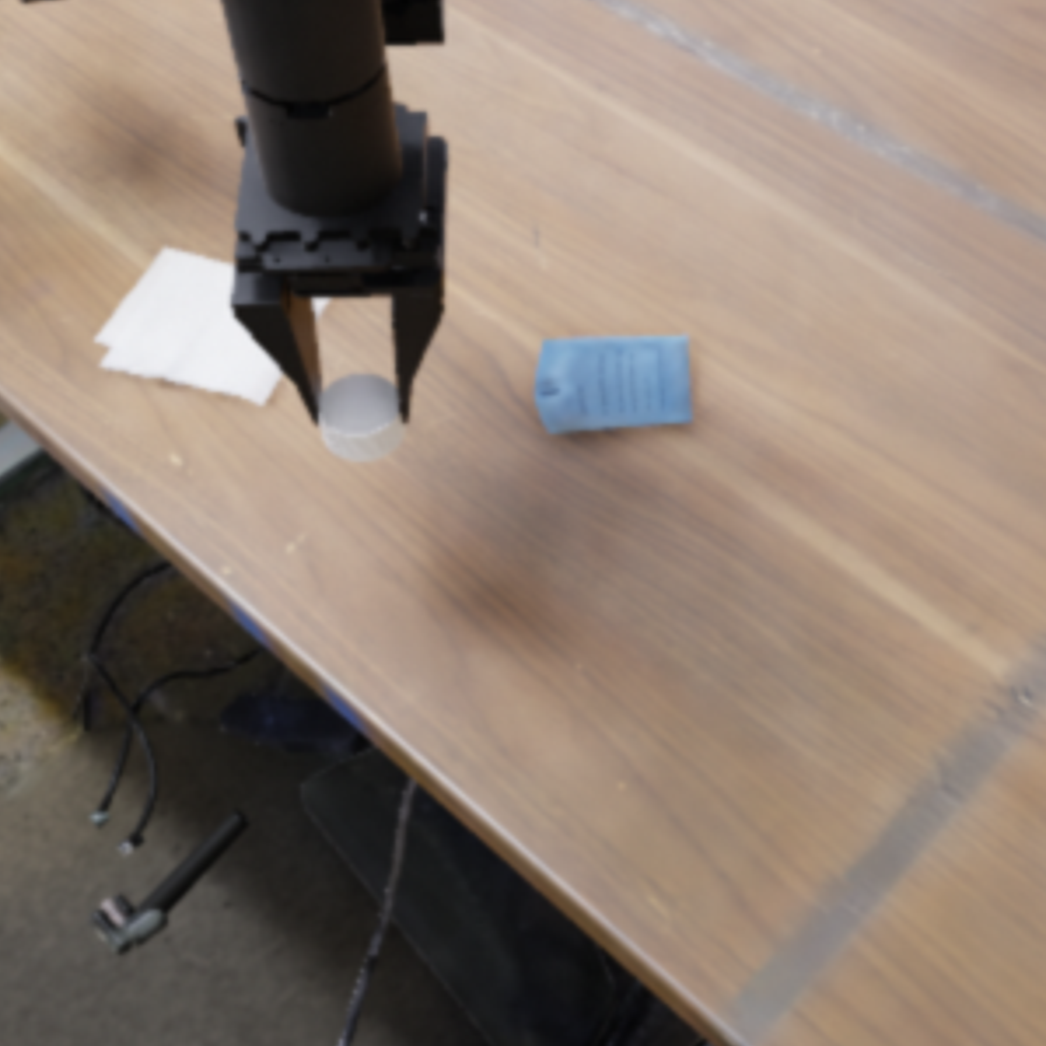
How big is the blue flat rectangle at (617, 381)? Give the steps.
Physical size: about 8.1 cm
Opposite edges: (535, 386), (688, 378)
Apparent size = sqrt((688 - 535)^2 + (386 - 378)^2) = 153 px
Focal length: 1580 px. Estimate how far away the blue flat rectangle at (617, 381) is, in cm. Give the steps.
Depth = focal length * physical size / apparent size = 1580 * 8.1 / 153 = 83.6 cm
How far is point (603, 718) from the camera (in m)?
0.724
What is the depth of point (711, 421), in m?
0.828
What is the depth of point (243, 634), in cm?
178.2
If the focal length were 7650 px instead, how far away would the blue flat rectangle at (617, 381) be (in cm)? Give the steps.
Depth = focal length * physical size / apparent size = 7650 * 8.1 / 153 = 405.0 cm
